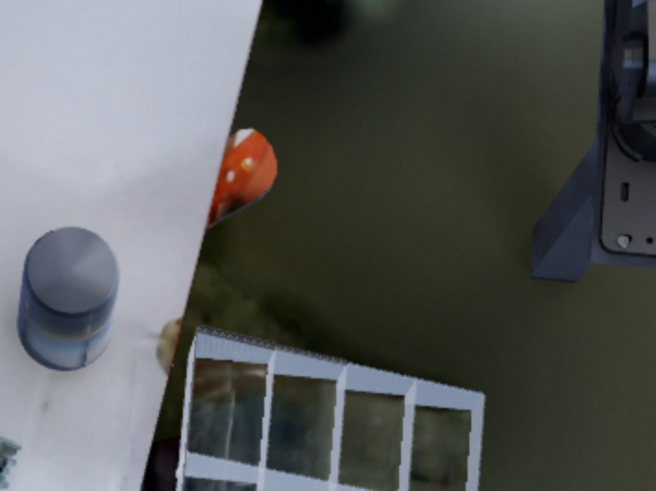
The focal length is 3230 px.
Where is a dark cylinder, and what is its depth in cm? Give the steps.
Pixel: (80, 316)
Opposite edges: (20, 293), (116, 304)
Size in the image = √((116 - 20)² + (304 - 293)²) = 97 px
True size ≈ 6.6 cm
Distance = focal length × true size / size in the image = 3230 × 6.6 / 97 = 219.8 cm
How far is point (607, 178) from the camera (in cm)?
236.1
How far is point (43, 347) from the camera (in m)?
2.294
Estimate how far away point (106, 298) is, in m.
2.184
